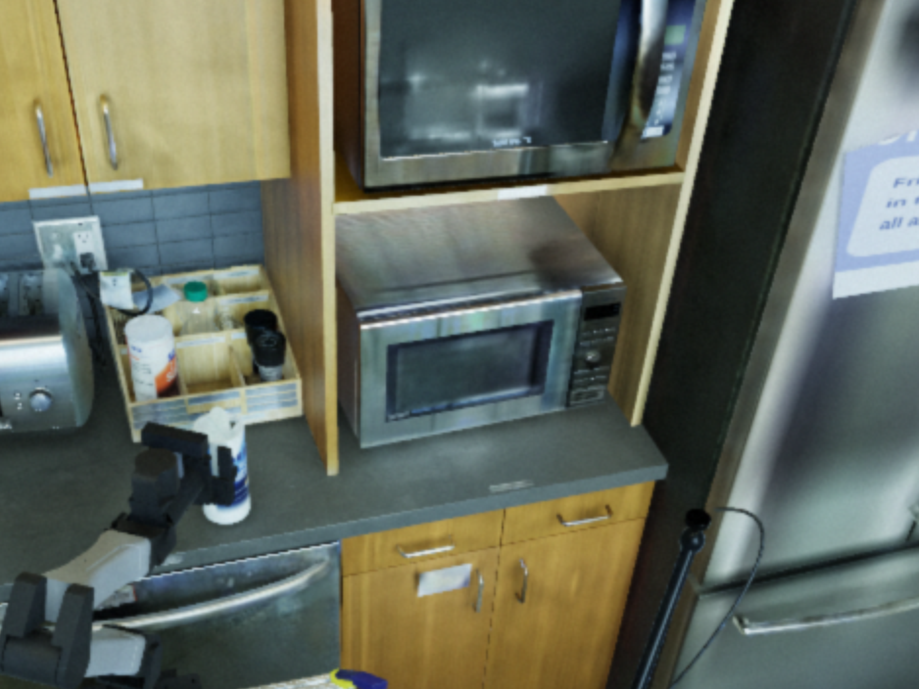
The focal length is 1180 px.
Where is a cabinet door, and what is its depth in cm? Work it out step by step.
Pixel: (206, 75)
Edge pixels: (65, 43), (283, 34)
Size in the image = √((283 − 65)² + (43 − 34)²) = 218 px
Physical size ≈ 29.4 cm
Distance = focal length × physical size ÷ size in the image = 1180 × 29.4 ÷ 218 = 159.1 cm
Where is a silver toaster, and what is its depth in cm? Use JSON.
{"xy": [18, 327], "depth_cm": 191.3}
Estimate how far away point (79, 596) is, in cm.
139.1
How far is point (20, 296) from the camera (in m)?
1.987
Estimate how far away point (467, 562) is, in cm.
217.8
